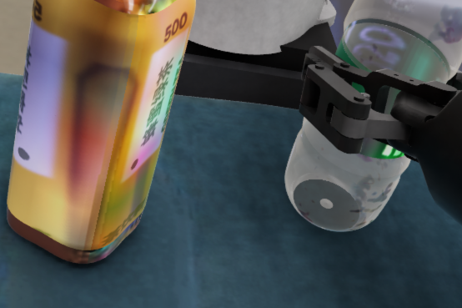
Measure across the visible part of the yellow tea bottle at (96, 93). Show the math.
Actual span ≈ 7.1 cm
Opposite edges: (23, 75), (169, 112)
Span in the image = sqrt((169 - 23)^2 + (112 - 75)^2) = 151 px
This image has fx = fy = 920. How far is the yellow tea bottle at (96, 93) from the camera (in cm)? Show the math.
Depth = focal length * actual span / span in the image = 920 * 7.1 / 151 = 43.3 cm
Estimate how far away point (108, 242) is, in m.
0.463
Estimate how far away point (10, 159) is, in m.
0.510
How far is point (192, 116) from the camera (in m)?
0.595
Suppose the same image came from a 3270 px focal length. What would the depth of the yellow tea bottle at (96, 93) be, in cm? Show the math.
Depth = focal length * actual span / span in the image = 3270 * 7.1 / 151 = 153.8 cm
